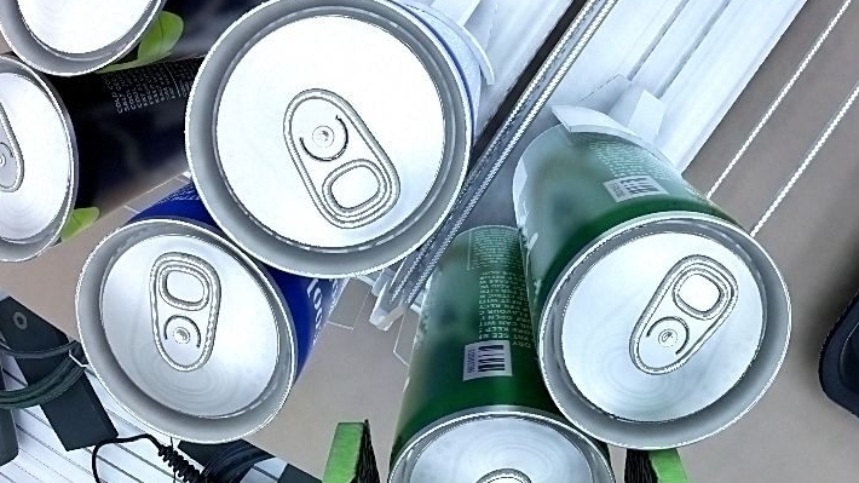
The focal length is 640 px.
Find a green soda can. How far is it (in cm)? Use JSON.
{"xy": [657, 300], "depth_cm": 12.1}
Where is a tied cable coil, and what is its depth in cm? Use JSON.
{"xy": [40, 396], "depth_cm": 43.4}
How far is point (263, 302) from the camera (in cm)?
12.1
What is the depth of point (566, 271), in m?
0.116
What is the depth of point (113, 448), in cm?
49.6
